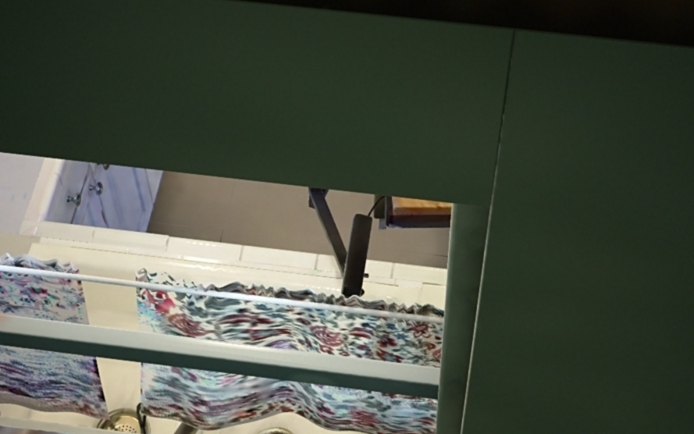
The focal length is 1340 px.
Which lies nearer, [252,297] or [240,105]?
[240,105]

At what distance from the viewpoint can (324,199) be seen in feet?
8.519

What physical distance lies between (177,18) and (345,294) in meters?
1.309

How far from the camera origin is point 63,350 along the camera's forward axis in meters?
1.770

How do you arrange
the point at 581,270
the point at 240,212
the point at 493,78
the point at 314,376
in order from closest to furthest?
the point at 493,78, the point at 581,270, the point at 314,376, the point at 240,212

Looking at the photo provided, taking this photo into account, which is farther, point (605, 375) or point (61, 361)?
point (61, 361)

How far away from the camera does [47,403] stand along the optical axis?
216.1cm

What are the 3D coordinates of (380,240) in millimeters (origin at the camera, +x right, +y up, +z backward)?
(97, -69, -3860)

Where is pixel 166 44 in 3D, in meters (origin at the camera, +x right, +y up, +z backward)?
(-0.151, 0.144, -1.122)

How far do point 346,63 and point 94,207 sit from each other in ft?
7.184

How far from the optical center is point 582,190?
1.202m

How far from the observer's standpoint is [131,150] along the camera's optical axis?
1254mm

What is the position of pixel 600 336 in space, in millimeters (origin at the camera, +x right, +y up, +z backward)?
(268, -126, -1405)

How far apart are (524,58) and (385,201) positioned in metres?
1.869

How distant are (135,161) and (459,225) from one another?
33.7cm

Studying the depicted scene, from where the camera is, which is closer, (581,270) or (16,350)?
(581,270)

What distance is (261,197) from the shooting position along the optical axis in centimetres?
395.4

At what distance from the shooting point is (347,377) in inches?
67.56

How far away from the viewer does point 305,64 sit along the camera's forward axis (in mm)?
1116

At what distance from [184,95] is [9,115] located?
0.180 m

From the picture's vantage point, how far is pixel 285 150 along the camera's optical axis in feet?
3.998

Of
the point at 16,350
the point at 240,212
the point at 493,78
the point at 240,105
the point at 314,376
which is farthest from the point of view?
the point at 240,212

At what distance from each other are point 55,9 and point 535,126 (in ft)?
1.356
